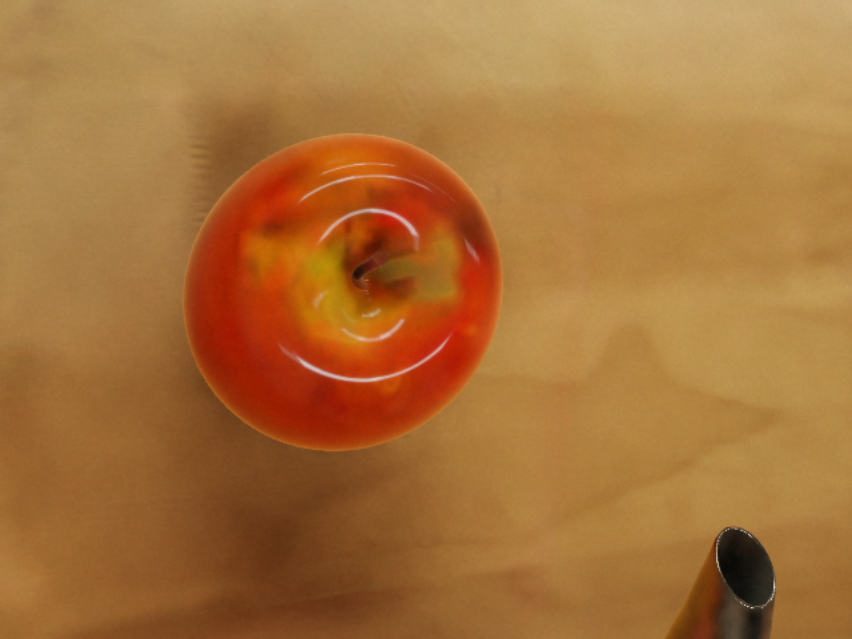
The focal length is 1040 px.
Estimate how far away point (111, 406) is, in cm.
28.3
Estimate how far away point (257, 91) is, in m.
0.31
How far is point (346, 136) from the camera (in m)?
0.24
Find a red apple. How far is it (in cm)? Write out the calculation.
Pixel: (380, 285)
Endpoints: (227, 407), (459, 175)
Apparent span = √((459 − 227)² + (407 − 175)²) = 328 px
Real span ≈ 7.4 cm
Depth = focal length × real span ÷ apparent span = 1040 × 7.4 ÷ 328 = 23.5 cm
